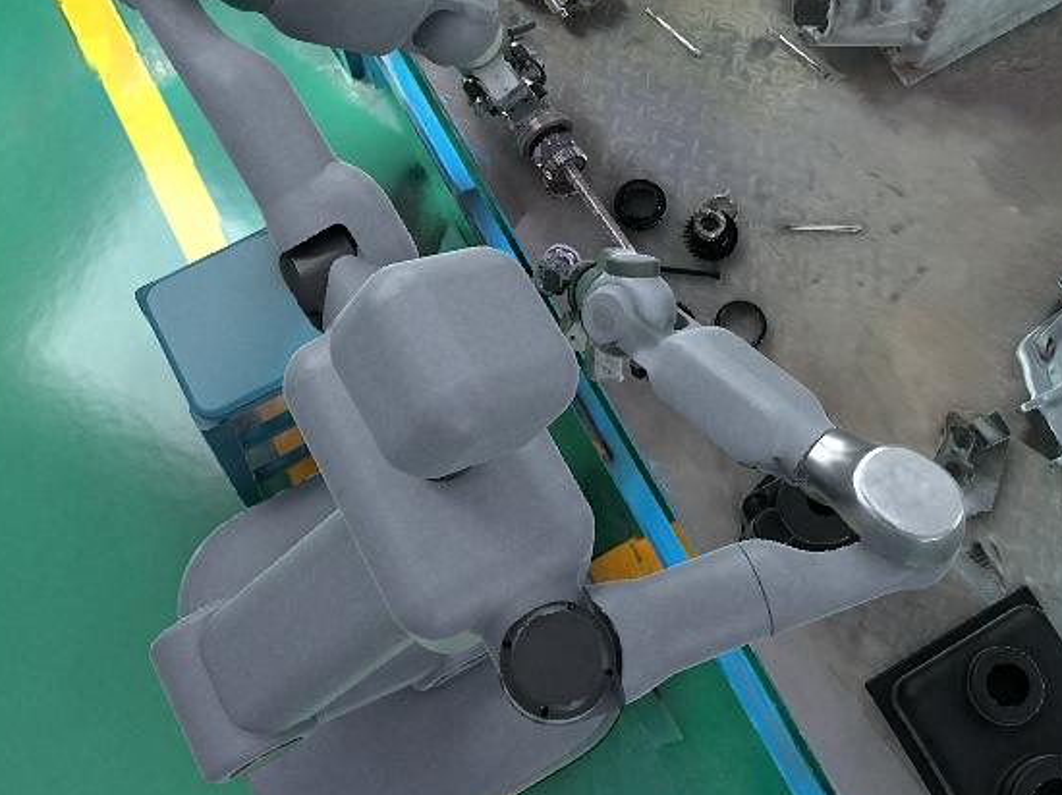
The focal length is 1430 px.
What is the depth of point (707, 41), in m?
1.962
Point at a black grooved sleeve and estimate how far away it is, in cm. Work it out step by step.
Location: (622, 211)
Opposite edges: (640, 179), (640, 231)
Size in pixels = 231 - 179 = 52 px
Real size ≈ 6.8 cm
Depth = focal length × real size / size in pixels = 1430 × 6.8 / 52 = 187.0 cm
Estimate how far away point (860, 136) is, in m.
1.918
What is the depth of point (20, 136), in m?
2.686
